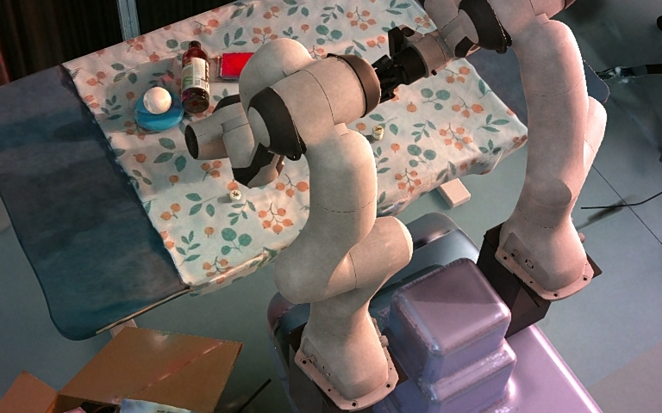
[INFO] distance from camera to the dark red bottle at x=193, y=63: 2.4 m
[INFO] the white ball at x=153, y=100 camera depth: 2.3 m
